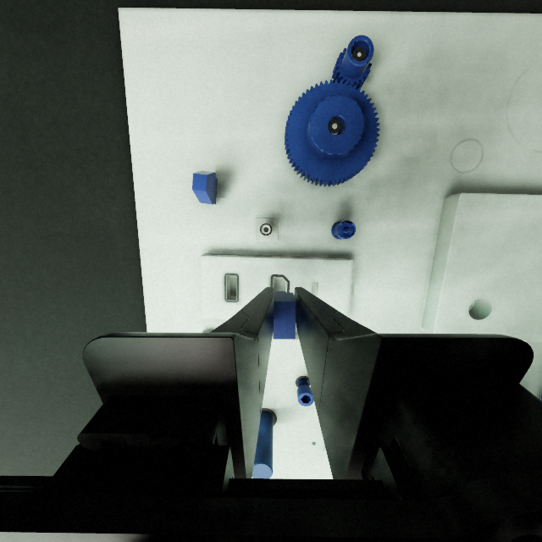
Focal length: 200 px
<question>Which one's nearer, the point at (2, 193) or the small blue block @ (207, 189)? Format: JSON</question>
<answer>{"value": "small blue block @ (207, 189)"}</answer>
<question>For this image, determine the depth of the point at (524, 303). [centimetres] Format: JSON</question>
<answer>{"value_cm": 14.8}</answer>
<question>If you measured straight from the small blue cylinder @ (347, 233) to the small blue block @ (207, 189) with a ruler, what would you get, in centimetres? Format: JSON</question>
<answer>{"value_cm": 9.9}</answer>
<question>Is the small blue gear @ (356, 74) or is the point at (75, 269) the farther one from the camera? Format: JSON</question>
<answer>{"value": "point at (75, 269)"}</answer>
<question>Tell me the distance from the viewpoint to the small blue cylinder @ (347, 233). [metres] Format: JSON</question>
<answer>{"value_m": 0.142}</answer>
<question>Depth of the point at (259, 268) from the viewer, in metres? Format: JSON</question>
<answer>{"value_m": 0.152}</answer>
